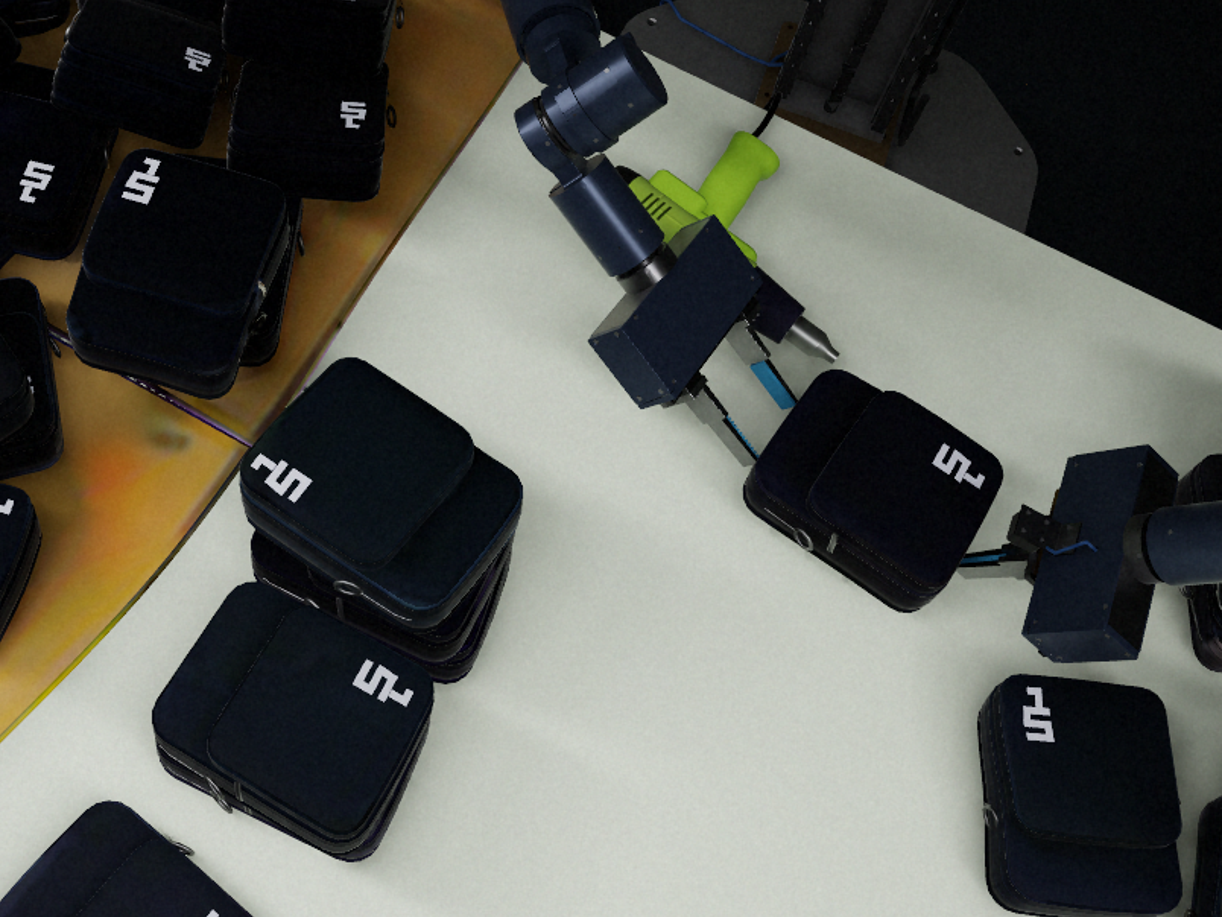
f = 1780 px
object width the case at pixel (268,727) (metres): 0.18
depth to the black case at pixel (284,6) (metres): 1.55
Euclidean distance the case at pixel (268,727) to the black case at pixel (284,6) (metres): 0.63
